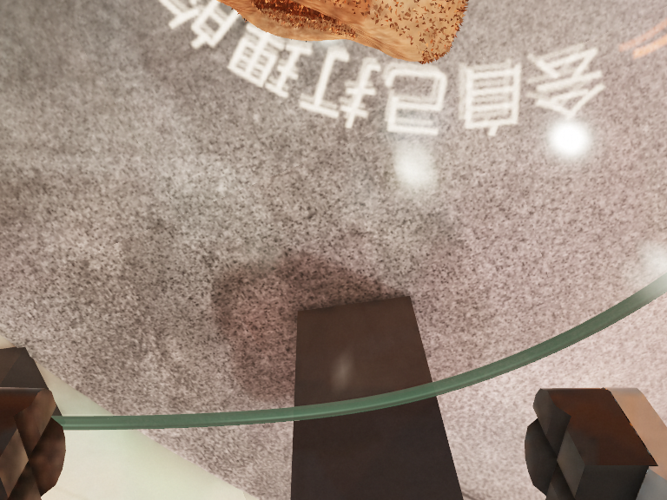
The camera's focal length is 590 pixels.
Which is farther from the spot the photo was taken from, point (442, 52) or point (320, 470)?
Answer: point (320, 470)
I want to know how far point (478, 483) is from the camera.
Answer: ~89.0 centimeters
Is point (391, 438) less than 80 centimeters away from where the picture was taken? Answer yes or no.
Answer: yes
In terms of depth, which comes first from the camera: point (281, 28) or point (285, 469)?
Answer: point (281, 28)
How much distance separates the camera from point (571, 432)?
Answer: ~8.4 centimeters
